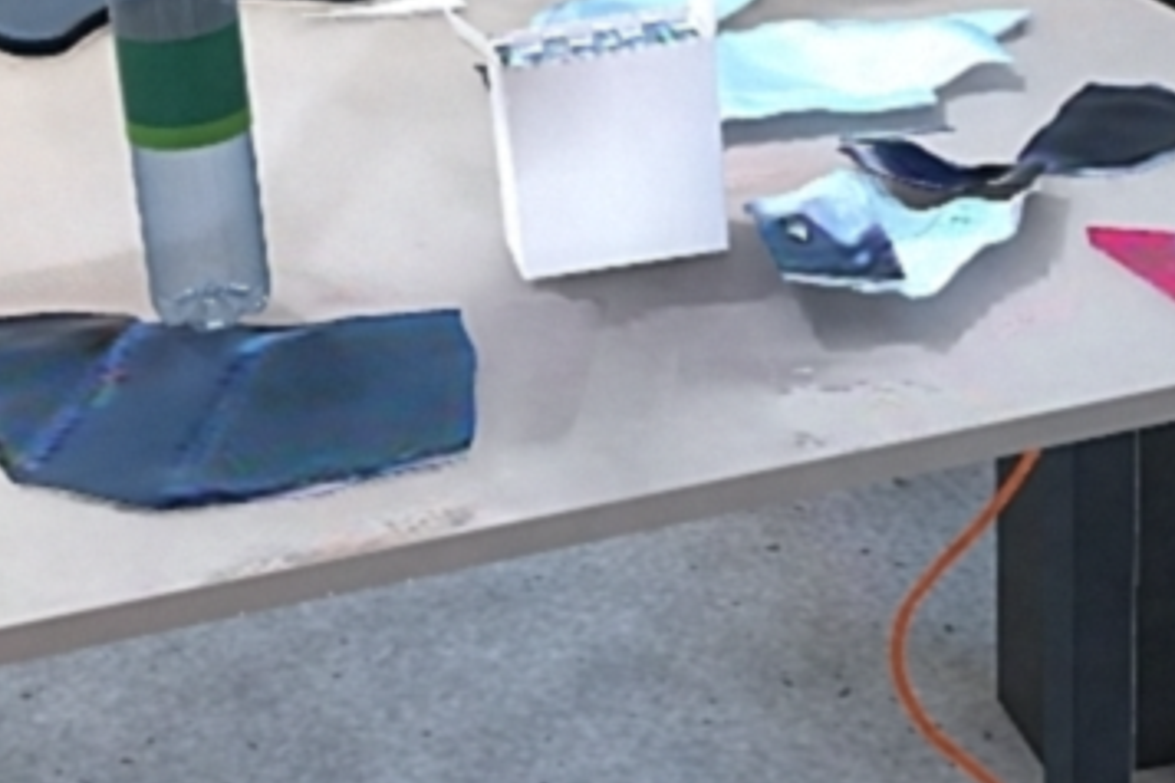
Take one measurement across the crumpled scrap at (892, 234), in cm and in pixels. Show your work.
Actual size ~ 11.8 cm
Endpoints: (757, 218), (984, 246)
Apparent size = sqrt((984 - 757)**2 + (246 - 218)**2) = 229 px
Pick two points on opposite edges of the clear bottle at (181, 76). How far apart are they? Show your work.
Actual size ~ 6.5 cm
Endpoints: (118, 84), (246, 68)
Apparent size = sqrt((246 - 118)**2 + (84 - 68)**2) = 129 px
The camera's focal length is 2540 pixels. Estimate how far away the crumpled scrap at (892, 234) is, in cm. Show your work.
Distance from the camera = focal length * actual size / apparent size = 2540 * 11.8 / 229 = 130.9 cm
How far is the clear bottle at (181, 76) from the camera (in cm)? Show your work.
Distance from the camera = focal length * actual size / apparent size = 2540 * 6.5 / 129 = 128.0 cm
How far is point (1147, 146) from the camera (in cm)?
142.2
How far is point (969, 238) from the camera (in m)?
1.285
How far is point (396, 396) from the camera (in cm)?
123.2
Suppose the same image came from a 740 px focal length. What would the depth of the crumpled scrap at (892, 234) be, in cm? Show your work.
Distance from the camera = focal length * actual size / apparent size = 740 * 11.8 / 229 = 38.1 cm
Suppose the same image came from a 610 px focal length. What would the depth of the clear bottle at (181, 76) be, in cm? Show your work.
Distance from the camera = focal length * actual size / apparent size = 610 * 6.5 / 129 = 30.7 cm
